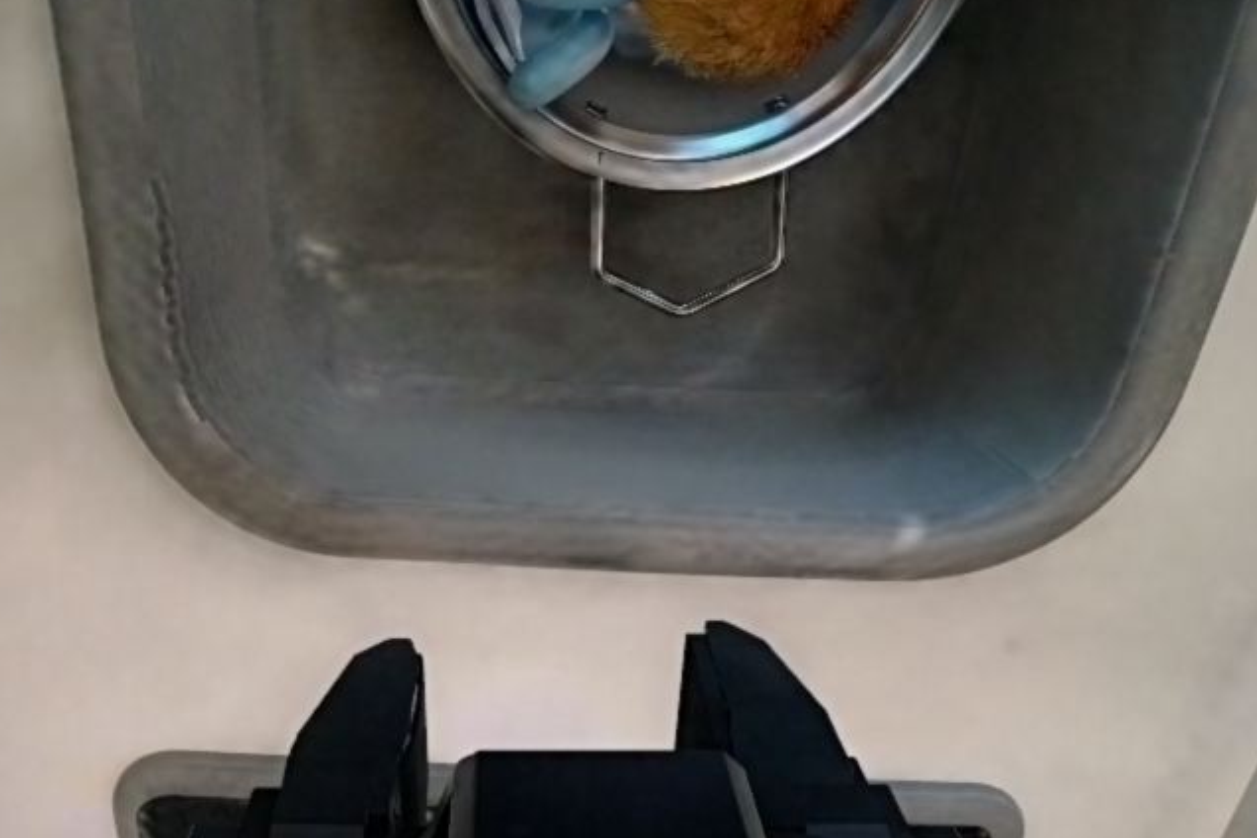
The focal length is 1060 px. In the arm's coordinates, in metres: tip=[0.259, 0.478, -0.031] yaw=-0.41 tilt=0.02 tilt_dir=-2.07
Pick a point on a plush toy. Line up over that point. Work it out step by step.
Plush toy: pixel (761, 34)
Where the gripper would land: (551, 592)
Offset right in the image ~ 0.033 m
Offset up in the image ~ 0.095 m
Image right, in the arm's axes = (cos(yaw), sin(yaw)) = (cos(-0.41), sin(-0.41)) = (0.917, -0.399)
Image up, in the arm's axes = (-sin(yaw), cos(yaw)) = (0.399, 0.917)
Move = offset right * image right + offset up * image up = 0.033 * (0.917, -0.399) + 0.095 * (0.399, 0.917) = (0.068, 0.074) m
New position = tip + move = (0.259, 0.478) + (0.068, 0.074) = (0.327, 0.552) m
Distance to move = sqrt(0.068**2 + 0.074**2) = 0.100 m
Already lined up (within 0.02 m)? 0.100 >= 0.02, so no
